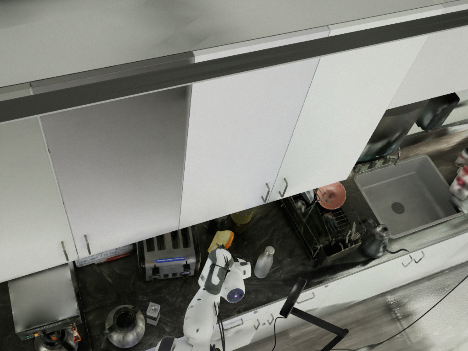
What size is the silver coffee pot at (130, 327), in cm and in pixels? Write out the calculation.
Real size ≈ 18.1 cm
Edge pixels: (121, 305), (121, 348)
Apparent size = 348 - 305 = 43 px
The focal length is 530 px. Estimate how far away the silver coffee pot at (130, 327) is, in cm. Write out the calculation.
Depth = focal length × real size / apparent size = 530 × 18.1 / 43 = 223.1 cm
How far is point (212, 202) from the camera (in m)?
2.030
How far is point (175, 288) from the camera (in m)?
2.450
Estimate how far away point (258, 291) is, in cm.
249.5
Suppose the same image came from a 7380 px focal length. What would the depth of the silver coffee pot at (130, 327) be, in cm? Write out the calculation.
Depth = focal length × real size / apparent size = 7380 × 18.1 / 43 = 3106.5 cm
